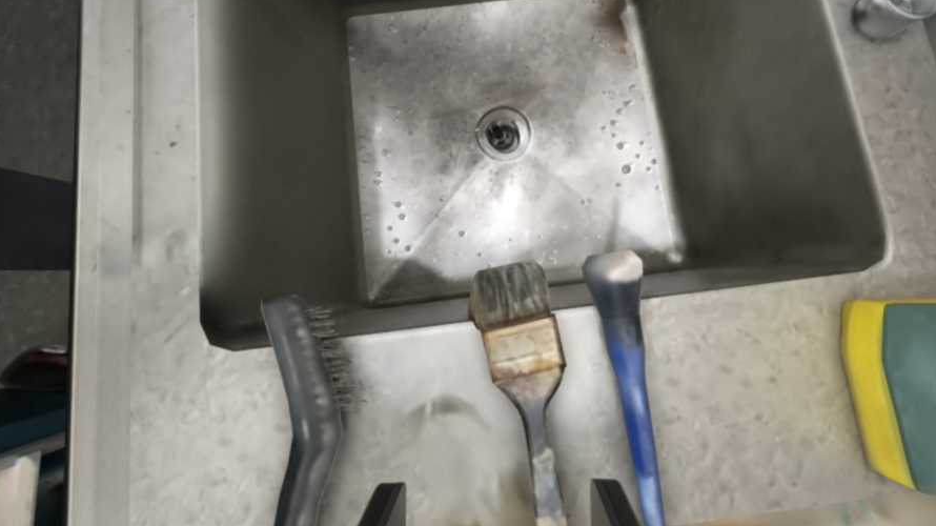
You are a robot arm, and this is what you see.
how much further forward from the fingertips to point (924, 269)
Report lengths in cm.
16 centimeters
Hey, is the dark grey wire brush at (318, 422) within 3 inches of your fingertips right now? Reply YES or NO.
NO
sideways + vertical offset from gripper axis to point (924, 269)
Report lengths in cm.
31 centimeters right; 5 centimeters up
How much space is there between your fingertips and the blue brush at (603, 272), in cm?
15 centimeters
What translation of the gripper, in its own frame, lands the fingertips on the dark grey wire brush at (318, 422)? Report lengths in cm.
12 centimeters left; 4 centimeters down; 14 centimeters forward
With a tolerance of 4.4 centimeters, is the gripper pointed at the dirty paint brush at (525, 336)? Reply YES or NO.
YES
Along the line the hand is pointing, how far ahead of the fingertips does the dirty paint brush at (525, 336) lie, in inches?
6 inches
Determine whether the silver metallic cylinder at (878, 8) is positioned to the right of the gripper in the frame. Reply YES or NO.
YES
